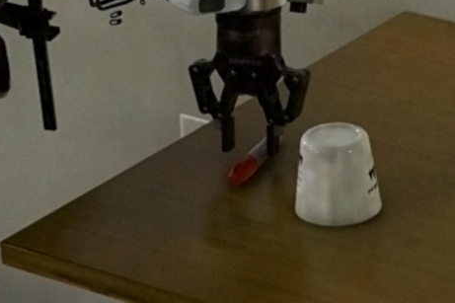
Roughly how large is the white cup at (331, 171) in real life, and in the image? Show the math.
Real span: about 11.7 cm
Edge pixels: (322, 124), (342, 225)
Span in the image = sqrt((342 - 322)^2 + (225 - 124)^2) = 103 px
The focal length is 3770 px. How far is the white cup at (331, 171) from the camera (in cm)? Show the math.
Distance = focal length * real span / span in the image = 3770 * 11.7 / 103 = 428.2 cm
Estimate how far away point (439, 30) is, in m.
4.64
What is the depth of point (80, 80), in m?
5.10
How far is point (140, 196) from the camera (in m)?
4.23
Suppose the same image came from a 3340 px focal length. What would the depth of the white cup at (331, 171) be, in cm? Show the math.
Distance = focal length * real span / span in the image = 3340 * 11.7 / 103 = 379.4 cm
